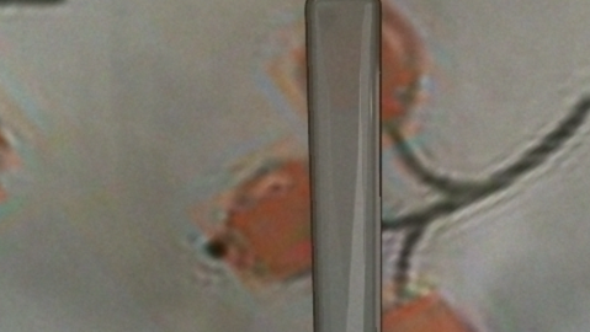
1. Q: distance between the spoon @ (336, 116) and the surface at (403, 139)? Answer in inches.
Roughly 0.5 inches.
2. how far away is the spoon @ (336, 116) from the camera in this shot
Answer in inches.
Roughly 6.3 inches.
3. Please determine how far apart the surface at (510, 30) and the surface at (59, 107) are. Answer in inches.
Roughly 2.9 inches.
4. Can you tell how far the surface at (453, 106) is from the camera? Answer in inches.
Roughly 6.4 inches.
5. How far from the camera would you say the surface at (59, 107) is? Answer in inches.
Roughly 6.5 inches.
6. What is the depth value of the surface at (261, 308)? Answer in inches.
Roughly 6.7 inches.
